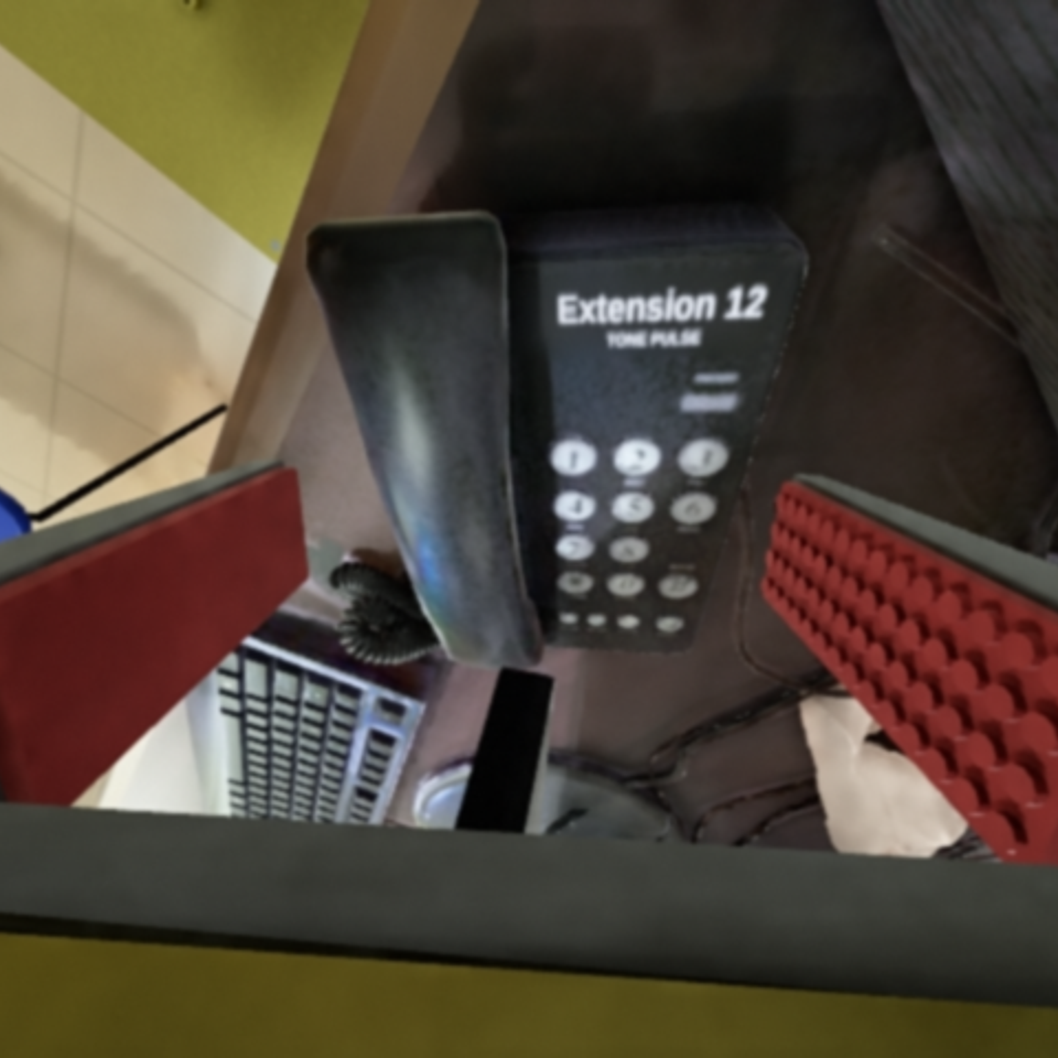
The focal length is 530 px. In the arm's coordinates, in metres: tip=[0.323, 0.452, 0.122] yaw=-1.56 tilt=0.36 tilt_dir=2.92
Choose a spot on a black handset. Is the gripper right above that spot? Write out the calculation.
Black handset: pixel (393, 303)
Where the gripper would land: (558, 375)
Offset right in the image ≈ -0.040 m
Offset up in the image ≈ 0.026 m
Image right, in the arm's axes = (cos(yaw), sin(yaw)) = (cos(-1.56), sin(-1.56)) = (0.011, -1.000)
Image up, in the arm's axes = (-sin(yaw), cos(yaw)) = (1.000, 0.011)
Move = offset right × image right + offset up × image up = -0.040 × (0.011, -1.000) + 0.026 × (1.000, 0.011) = (0.026, 0.040) m
Target = tip + move = (0.323, 0.452) + (0.026, 0.040) = (0.349, 0.492) m
Distance to move = √(0.026² + 0.040²) = 0.048 m
Lined up (within 0.02 m)? 0.048 ≥ 0.02, so no
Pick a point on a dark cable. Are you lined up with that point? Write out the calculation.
Dark cable: pixel (814, 684)
Where the gripper would land: (558, 375)
Offset right in the image ≈ 0.145 m
Offset up in the image ≈ -0.182 m
Image right, in the arm's axes = (cos(yaw), sin(yaw)) = (cos(-1.56), sin(-1.56)) = (0.011, -1.000)
Image up, in the arm's axes = (-sin(yaw), cos(yaw)) = (1.000, 0.011)
Move = offset right × image right + offset up × image up = 0.145 × (0.011, -1.000) + (-0.182) × (1.000, 0.011) = (-0.180, -0.147) m
Target = tip + move = (0.323, 0.452) + (-0.180, -0.147) = (0.143, 0.305) m
Distance to move = √((-0.180)² + (-0.147)²) = 0.232 m
Lined up (within 0.02 m)? 0.232 ≥ 0.02, so no
